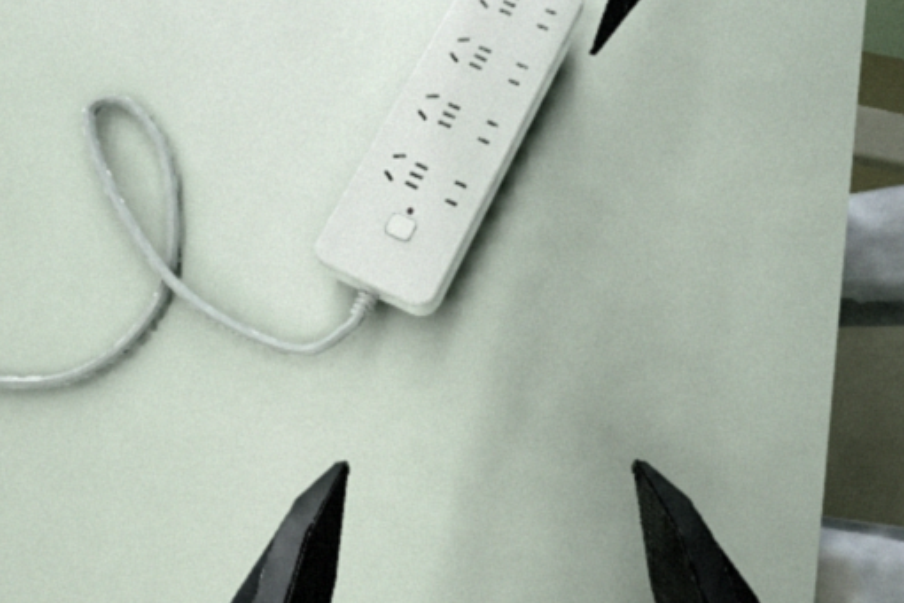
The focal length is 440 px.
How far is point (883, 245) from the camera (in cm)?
29.3
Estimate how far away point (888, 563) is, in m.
0.251
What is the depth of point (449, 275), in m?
0.231
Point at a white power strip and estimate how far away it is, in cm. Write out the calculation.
Pixel: (467, 140)
Endpoints: (390, 113), (506, 171)
Apparent size = √((506 − 390)² + (171 − 113)²) = 130 px
Actual size ≈ 7.0 cm
Distance = focal length × actual size ÷ apparent size = 440 × 7.0 ÷ 130 = 23.7 cm
